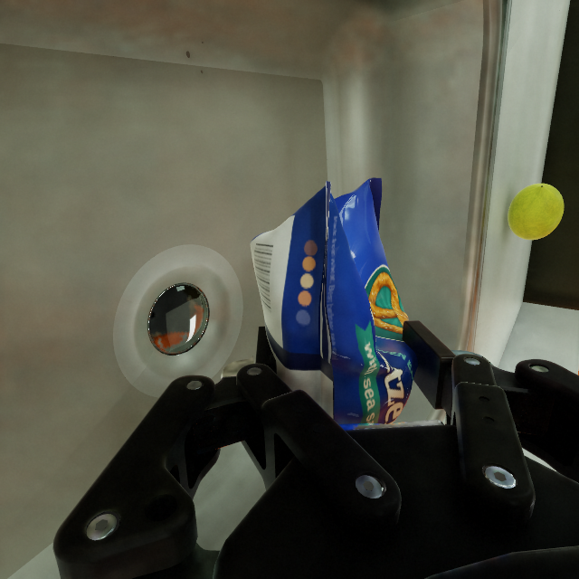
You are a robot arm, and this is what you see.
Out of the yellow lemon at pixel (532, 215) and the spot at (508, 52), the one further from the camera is the yellow lemon at pixel (532, 215).
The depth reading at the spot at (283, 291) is 5 inches.
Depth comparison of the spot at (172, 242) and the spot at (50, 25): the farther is the spot at (172, 242).
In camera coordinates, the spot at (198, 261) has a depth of 9 inches.
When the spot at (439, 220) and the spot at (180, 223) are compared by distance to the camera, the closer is the spot at (180, 223).
